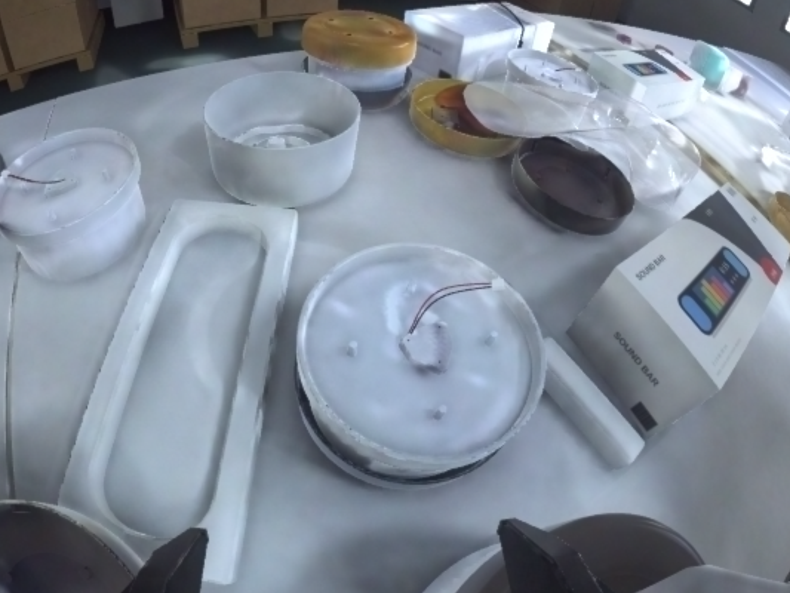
Which side would I find the white printed carton located at (684, 349) on relative to my fingers, left or right? Format: JSON

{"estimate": "right"}

Going 5in along the direction the fingers point: short of the surface at (632, 381) still? Format: JSON

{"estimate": true}

If you want to line up with the white cylinder located at (403, 398), is it a left or a right move? Format: JSON

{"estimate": "right"}

